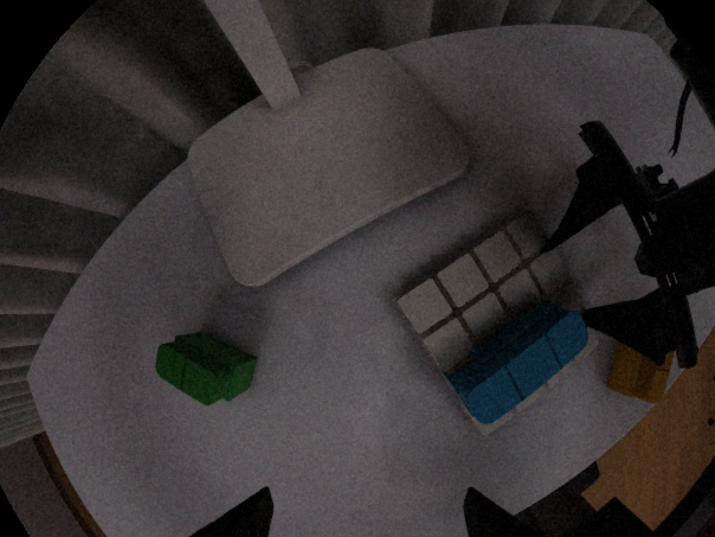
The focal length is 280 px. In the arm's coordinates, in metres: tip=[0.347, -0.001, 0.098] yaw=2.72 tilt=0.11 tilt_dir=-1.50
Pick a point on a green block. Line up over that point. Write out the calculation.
Green block: at (180, 366)
Where the gripper would land: (380, 381)
Offset right in the image: about -0.138 m
Offset up in the image: about 0.018 m
Image right, in the arm's axes = (cos(yaw), sin(yaw)) = (cos(2.72), sin(2.72)) = (-0.912, 0.409)
Image up, in the arm's axes = (-sin(yaw), cos(yaw)) = (-0.409, -0.912)
Move = offset right * image right + offset up * image up = -0.138 * (-0.912, 0.409) + 0.018 * (-0.409, -0.912) = (0.118, -0.073) m
Target = tip + move = (0.347, -0.001) + (0.118, -0.073) = (0.465, -0.074) m
Distance to move = sqrt(0.118^2 + (-0.073)^2) = 0.139 m
Lined up before the move (within 0.02 m)? 0.139 >= 0.02, so no
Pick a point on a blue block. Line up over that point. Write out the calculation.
Blue block: at (555, 343)
Where the gripper would land: (380, 381)
Offset right in the image: about 0.108 m
Offset up in the image: about 0.038 m
Image right, in the arm's axes = (cos(yaw), sin(yaw)) = (cos(2.72), sin(2.72)) = (-0.912, 0.409)
Image up, in the arm's axes = (-sin(yaw), cos(yaw)) = (-0.409, -0.912)
Move = offset right * image right + offset up * image up = 0.108 * (-0.912, 0.409) + 0.038 * (-0.409, -0.912) = (-0.114, 0.010) m
Target = tip + move = (0.347, -0.001) + (-0.114, 0.010) = (0.233, 0.009) m
Distance to move = sqrt((-0.114)^2 + 0.010^2) = 0.114 m
Lined up before the move (within 0.02 m)? 0.114 >= 0.02, so no
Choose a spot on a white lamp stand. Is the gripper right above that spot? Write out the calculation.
White lamp stand: at (382, 126)
Where the gripper would land: (380, 381)
Offset right in the image: about 0.003 m
Offset up in the image: about 0.200 m
Image right, in the arm's axes = (cos(yaw), sin(yaw)) = (cos(2.72), sin(2.72)) = (-0.912, 0.409)
Image up, in the arm's axes = (-sin(yaw), cos(yaw)) = (-0.409, -0.912)
Move = offset right * image right + offset up * image up = 0.003 * (-0.912, 0.409) + 0.200 * (-0.409, -0.912) = (-0.085, -0.181) m
Target = tip + move = (0.347, -0.001) + (-0.085, -0.181) = (0.262, -0.182) m
Distance to move = sqrt((-0.085)^2 + (-0.181)^2) = 0.200 m
Lined up (within 0.02 m)? 0.200 >= 0.02, so no
